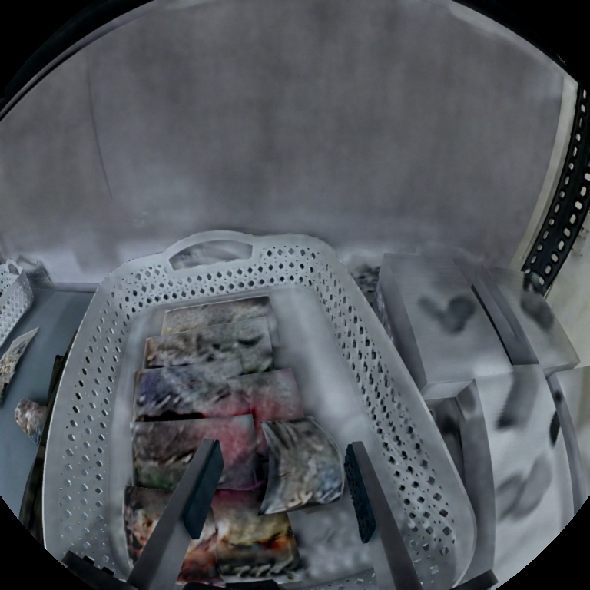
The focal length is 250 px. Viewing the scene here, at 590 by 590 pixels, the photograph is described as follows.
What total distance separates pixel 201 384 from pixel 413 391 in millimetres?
167

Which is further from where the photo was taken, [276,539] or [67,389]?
[67,389]

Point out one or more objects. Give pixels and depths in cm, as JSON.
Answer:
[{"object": "box", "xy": [433, 311], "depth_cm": 16.3}, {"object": "white basket", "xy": [306, 360], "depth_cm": 22.7}, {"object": "flat packet", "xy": [160, 402], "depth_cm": 17.8}]

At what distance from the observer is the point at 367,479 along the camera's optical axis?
3.22 inches

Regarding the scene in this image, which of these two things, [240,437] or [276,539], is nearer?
[276,539]

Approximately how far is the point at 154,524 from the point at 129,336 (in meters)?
0.20

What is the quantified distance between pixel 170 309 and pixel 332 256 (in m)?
0.20

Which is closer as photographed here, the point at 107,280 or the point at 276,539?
the point at 276,539

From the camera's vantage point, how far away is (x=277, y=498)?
12.3 cm

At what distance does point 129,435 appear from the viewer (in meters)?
0.16

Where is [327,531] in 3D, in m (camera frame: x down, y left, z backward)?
(0.166, -0.023, -0.115)

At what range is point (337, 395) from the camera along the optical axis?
20.0 cm

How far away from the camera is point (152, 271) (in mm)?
253

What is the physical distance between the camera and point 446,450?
99mm

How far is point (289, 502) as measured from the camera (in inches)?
4.83

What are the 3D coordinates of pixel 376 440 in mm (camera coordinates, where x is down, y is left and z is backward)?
(115, -65, -164)

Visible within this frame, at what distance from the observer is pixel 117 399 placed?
18.2 centimetres

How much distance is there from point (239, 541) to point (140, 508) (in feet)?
0.25
